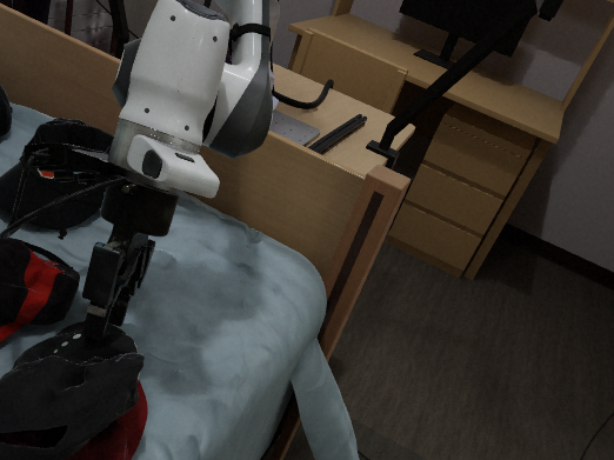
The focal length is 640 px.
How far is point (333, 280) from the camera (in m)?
1.14
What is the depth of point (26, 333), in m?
0.80
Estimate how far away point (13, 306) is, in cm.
76.6
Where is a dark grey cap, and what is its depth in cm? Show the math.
Location: (39, 384)
Edges: (9, 370), (75, 452)
Apparent span = √((75 − 9)² + (452 − 370)²) = 105 px
True span ≈ 10.2 cm
Depth = focal length × true span / apparent span = 640 × 10.2 / 105 = 62.2 cm
